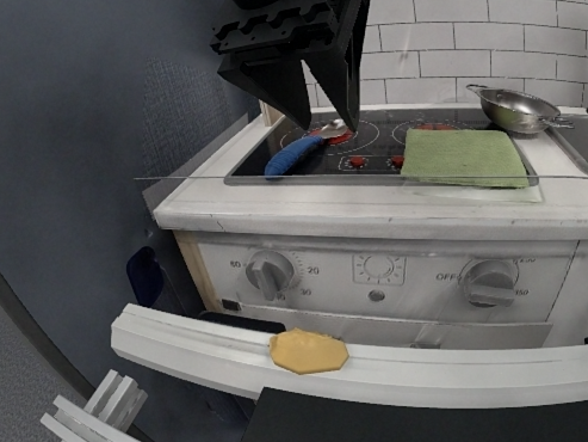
(1) Measure how far the surface at (141,385) and the oven knob at pixel (261,276) are from each other.
Options: 25.4 cm | 12.2 cm
Solution: 25.4 cm
(2) How far does the silver metal cookware at pixel (525,108) sit from the spoon at pixel (330,129)?
Options: 23.9 cm | 16.2 cm | 35.3 cm | 11.0 cm
Solution: 23.9 cm
(3) What's the camera depth reading for the spoon at pixel (330,129)?
Options: 36.9 cm | 24.3 cm
Solution: 36.9 cm
(4) depth of the surface at (488,140)
Options: 10.9 cm | 28.4 cm | 17.6 cm
Solution: 28.4 cm
